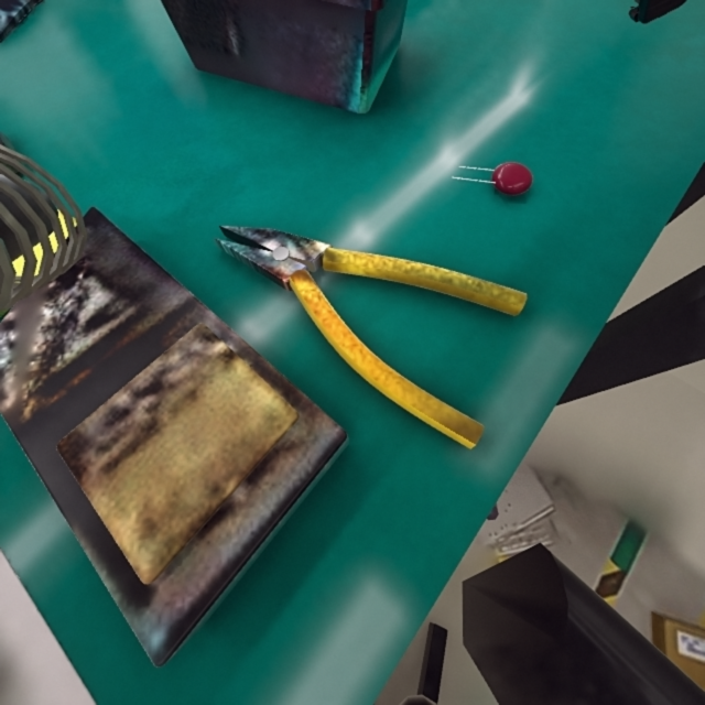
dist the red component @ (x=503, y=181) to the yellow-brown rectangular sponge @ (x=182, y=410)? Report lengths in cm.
17.3 centimeters
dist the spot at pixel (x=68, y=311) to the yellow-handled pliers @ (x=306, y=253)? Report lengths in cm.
9.2 centimeters
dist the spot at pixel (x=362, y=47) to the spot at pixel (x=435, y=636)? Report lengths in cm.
99.3 centimeters
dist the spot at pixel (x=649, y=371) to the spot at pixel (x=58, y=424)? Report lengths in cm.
48.2 centimeters
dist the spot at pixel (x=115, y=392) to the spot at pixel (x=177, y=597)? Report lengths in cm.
6.4 centimeters
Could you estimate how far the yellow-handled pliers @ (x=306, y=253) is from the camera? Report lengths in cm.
13.4 centimeters
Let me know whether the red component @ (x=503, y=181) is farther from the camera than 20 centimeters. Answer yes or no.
no
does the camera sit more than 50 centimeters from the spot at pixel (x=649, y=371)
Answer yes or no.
no
